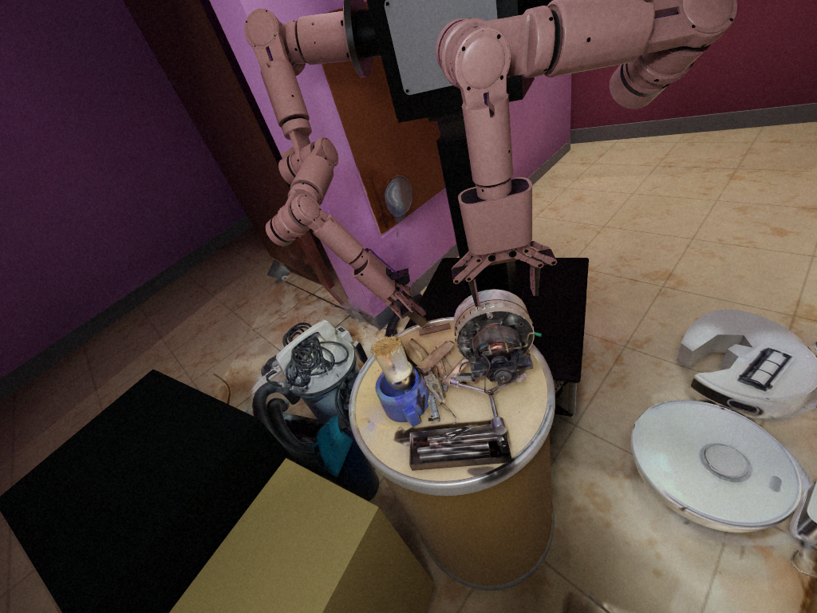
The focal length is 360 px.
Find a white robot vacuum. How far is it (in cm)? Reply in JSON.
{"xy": [699, 483], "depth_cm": 91.0}
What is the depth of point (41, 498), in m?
0.707
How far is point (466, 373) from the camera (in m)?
0.649
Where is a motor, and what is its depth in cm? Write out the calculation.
Pixel: (484, 336)
Edges: (496, 289), (499, 382)
Span in pixels = √((499 - 496)² + (382 - 289)²) = 93 px
Physical span ≈ 17.0 cm
Distance from the camera = focal length × physical span / span in pixels = 360 × 17.0 / 93 = 65.8 cm
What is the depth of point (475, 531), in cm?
68.5
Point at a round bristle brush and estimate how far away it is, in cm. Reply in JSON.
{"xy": [391, 353], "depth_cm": 61.8}
